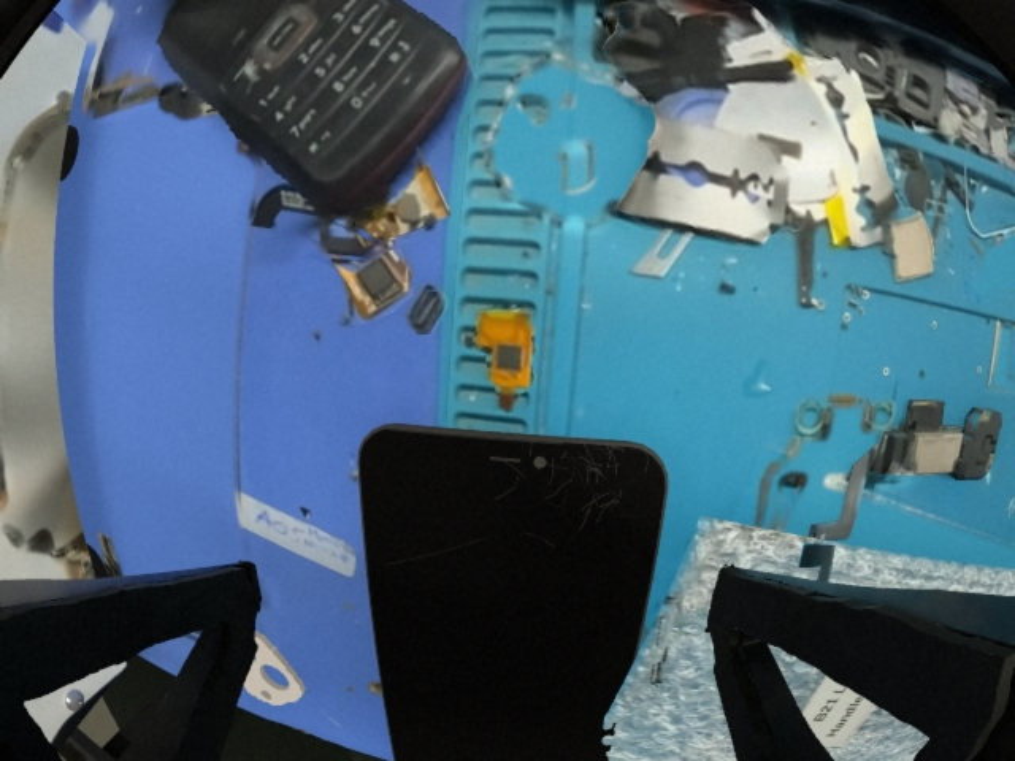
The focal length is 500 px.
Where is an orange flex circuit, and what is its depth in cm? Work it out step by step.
Position in the image: (514, 355)
Opposite edges: (501, 309), (508, 413)
Size in pixels = √((508 - 501)² + (413 - 309)²) = 104 px
Real size ≈ 2.2 cm
Distance = focal length × real size / size in pixels = 500 × 2.2 / 104 = 10.6 cm
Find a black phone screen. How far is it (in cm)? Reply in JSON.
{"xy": [503, 638], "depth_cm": 11.6}
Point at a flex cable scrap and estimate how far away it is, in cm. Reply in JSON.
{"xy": [365, 278], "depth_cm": 10.9}
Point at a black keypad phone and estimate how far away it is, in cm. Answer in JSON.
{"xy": [349, 152], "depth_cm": 9.3}
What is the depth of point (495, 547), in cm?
11.1
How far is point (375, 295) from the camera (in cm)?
10.9
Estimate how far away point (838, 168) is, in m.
0.08
